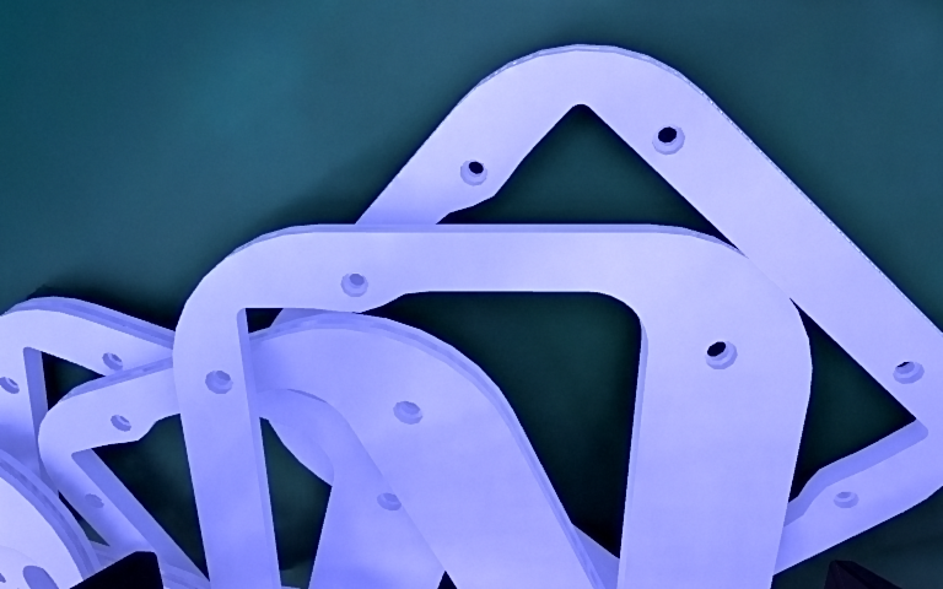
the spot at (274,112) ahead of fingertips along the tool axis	15 mm.
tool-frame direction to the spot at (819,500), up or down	Up.
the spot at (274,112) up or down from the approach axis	Up.
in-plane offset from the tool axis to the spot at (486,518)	0 mm to the left and 9 mm up.
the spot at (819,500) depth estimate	105 mm.
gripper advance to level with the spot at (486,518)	5 mm.
